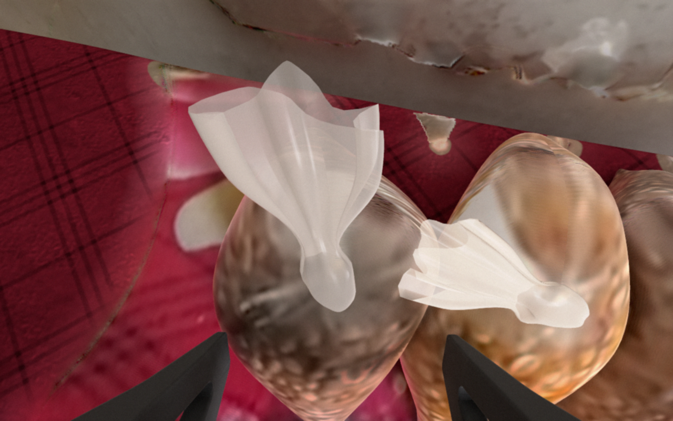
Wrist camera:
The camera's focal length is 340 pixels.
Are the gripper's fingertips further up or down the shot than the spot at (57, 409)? up
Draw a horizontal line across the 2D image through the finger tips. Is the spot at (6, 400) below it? yes
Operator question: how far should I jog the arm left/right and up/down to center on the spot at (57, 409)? left by 13.1 cm and down by 6.3 cm
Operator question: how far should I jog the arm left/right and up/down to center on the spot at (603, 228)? right by 8.3 cm and up by 3.8 cm
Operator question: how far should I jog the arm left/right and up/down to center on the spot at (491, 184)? right by 5.6 cm and up by 4.6 cm
